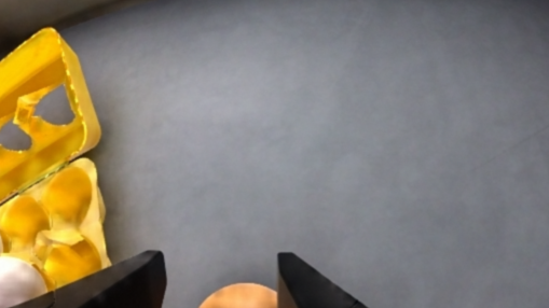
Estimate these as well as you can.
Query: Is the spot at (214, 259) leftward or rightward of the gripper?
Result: It's left for the spot at (214, 259).
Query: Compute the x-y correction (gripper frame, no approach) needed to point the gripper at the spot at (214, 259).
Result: The in-plane displacement from the gripper axis to the spot at (214, 259) amounts to 0.6 in to the left and 1.4 in down.
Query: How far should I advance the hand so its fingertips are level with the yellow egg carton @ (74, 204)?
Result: Estimated 4.5 in.
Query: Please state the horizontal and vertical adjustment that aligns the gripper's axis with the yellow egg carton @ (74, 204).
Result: The gripper should go 4.4 in to the left and 0.8 in down.
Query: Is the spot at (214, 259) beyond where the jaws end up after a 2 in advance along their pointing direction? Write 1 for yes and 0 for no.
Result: 1
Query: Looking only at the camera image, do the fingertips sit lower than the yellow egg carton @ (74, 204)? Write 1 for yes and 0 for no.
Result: 1.
